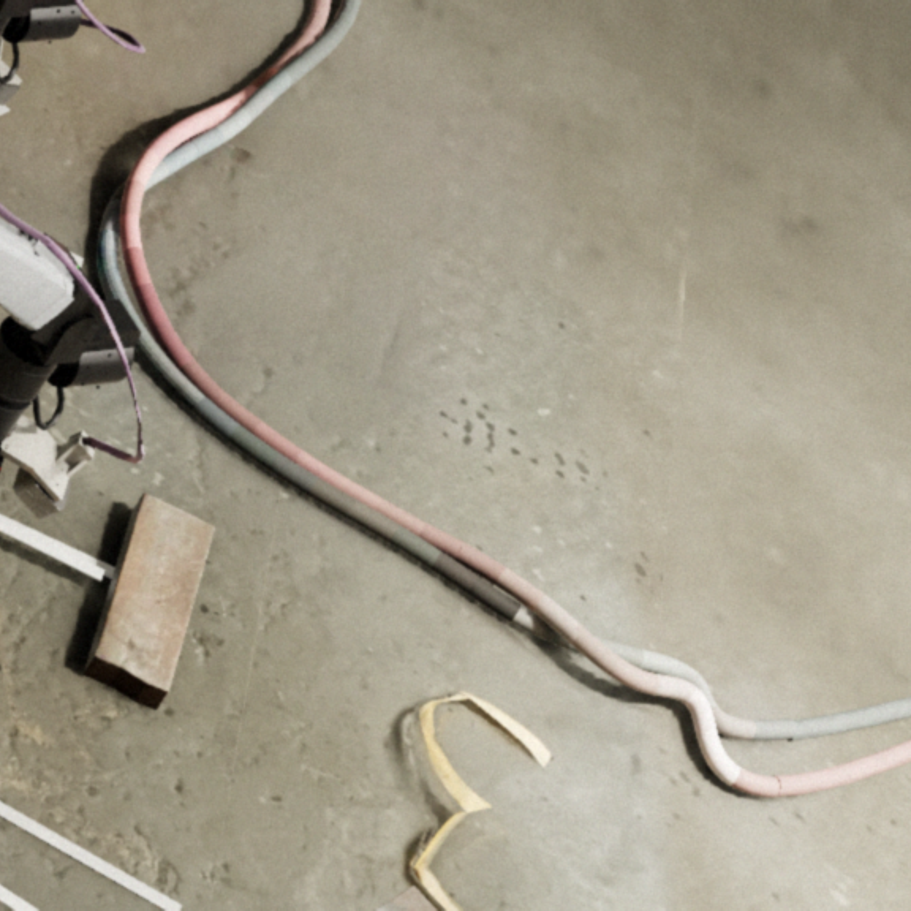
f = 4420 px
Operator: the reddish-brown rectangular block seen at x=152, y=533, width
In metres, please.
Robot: 0.07
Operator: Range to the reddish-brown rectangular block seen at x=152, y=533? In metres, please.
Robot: 3.82
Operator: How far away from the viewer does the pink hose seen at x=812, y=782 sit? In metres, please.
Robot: 4.00
